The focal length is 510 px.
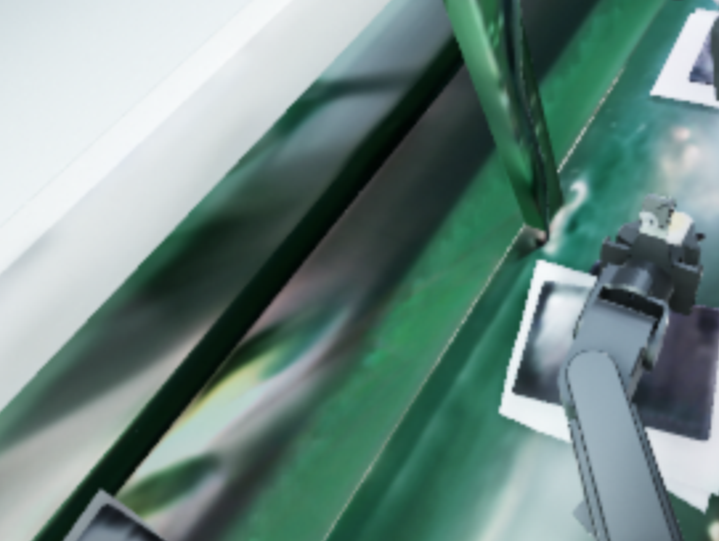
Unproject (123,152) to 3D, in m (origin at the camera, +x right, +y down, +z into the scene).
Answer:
(-0.101, -0.062, 0.319)

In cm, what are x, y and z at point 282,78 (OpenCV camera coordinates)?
(-3.3, -12.0, 34.8)

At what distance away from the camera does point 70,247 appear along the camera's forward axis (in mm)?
322

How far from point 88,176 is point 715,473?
0.57 meters

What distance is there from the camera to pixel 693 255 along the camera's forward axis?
414mm

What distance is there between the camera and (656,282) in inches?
16.10

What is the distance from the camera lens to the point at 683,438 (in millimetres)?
474

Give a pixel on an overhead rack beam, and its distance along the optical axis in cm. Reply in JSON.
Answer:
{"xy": [250, 72], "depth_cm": 33.5}

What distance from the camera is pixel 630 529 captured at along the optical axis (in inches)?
11.81

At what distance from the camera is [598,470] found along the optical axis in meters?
0.33

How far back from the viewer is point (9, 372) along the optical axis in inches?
13.09

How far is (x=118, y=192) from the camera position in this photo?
32.3cm
